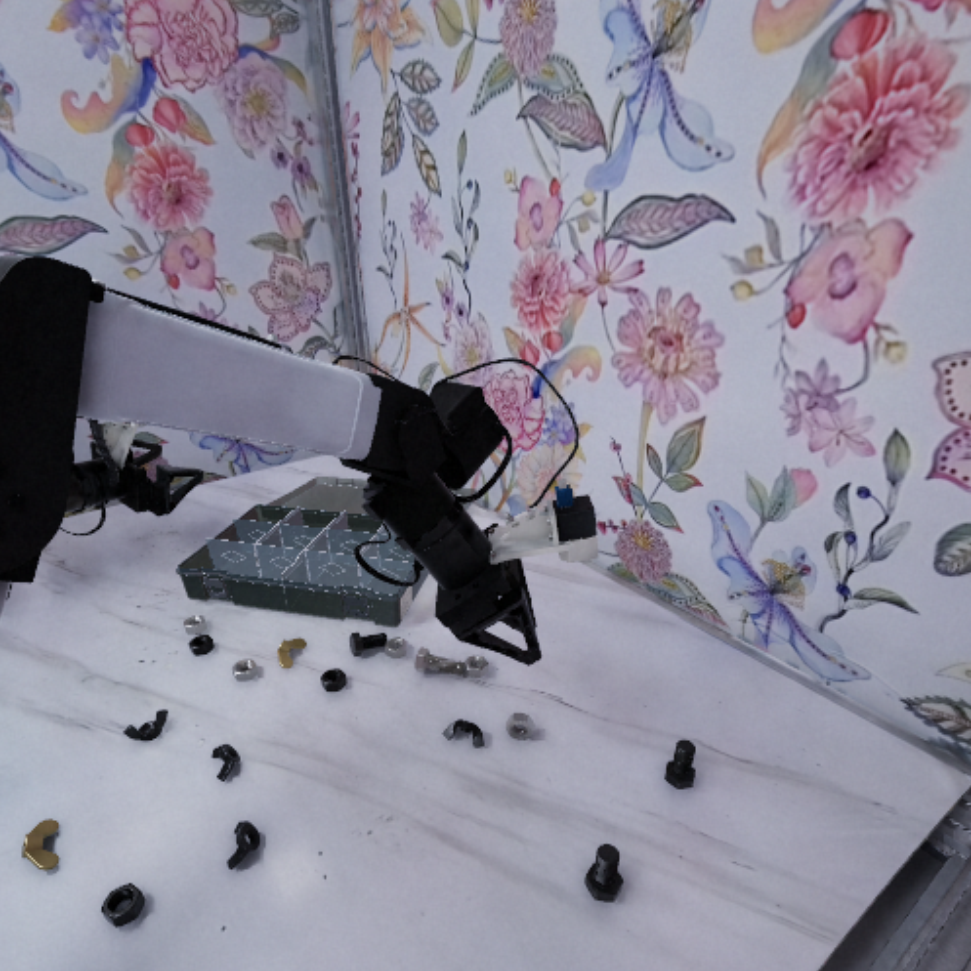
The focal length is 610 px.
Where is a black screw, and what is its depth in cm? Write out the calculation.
Pixel: (604, 880)
Endpoints: (603, 844), (603, 902)
Span in the image = 902 - 844 = 58 px
Actual span ≈ 4.3 cm
Distance = focal length × actual span / span in the image = 610 × 4.3 / 58 = 45.2 cm
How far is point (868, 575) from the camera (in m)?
0.597
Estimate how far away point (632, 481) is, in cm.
80.7
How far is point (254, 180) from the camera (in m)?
1.039
